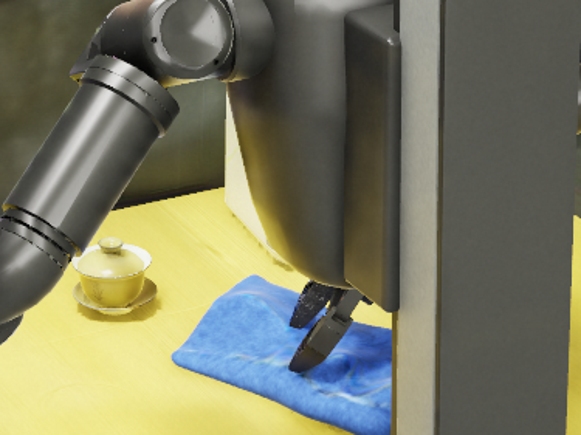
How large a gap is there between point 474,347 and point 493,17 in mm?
325

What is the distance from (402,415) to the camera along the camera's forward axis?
9.410 ft

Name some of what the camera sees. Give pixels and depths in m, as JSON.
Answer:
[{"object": "teacup lid", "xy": [112, 256], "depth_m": 3.487}]

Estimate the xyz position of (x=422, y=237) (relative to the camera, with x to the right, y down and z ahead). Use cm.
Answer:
(12.0, 1.8, 275.5)

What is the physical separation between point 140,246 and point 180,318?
0.200m

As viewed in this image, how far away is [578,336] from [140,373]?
505 millimetres

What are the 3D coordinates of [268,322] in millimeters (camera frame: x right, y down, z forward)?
(-24, 118, 3393)

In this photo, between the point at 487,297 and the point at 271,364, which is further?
the point at 271,364

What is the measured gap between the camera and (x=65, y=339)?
345.1 cm

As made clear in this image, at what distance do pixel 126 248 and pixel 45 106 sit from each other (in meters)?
0.255

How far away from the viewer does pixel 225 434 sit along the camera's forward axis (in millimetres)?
3247

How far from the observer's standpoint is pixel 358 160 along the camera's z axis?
2805 millimetres

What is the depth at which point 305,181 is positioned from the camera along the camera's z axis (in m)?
2.850

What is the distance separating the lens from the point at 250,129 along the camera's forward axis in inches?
112.68

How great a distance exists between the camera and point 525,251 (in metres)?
2.780

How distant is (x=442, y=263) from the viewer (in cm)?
274.0

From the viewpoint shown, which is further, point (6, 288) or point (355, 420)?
point (355, 420)

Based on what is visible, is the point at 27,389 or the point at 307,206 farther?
the point at 27,389
